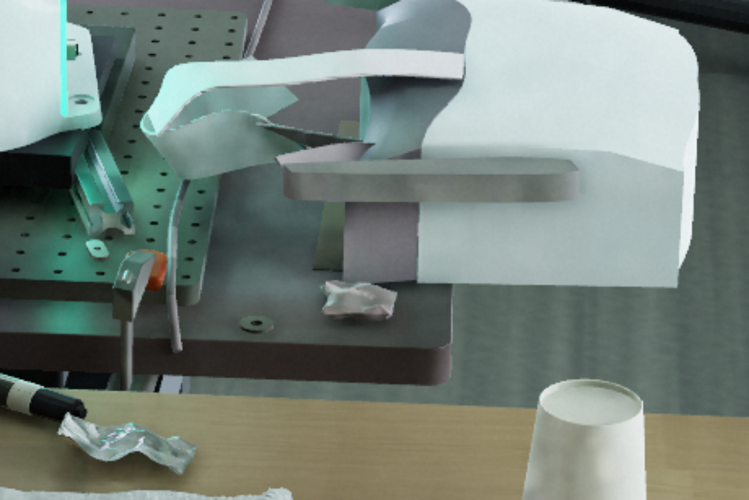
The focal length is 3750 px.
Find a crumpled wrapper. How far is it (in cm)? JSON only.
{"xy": [175, 448], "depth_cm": 198.1}
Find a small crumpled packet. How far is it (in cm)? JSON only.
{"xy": [337, 292], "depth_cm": 222.4}
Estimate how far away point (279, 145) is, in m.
2.318
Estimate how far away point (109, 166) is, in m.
2.333
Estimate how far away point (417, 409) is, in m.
2.040
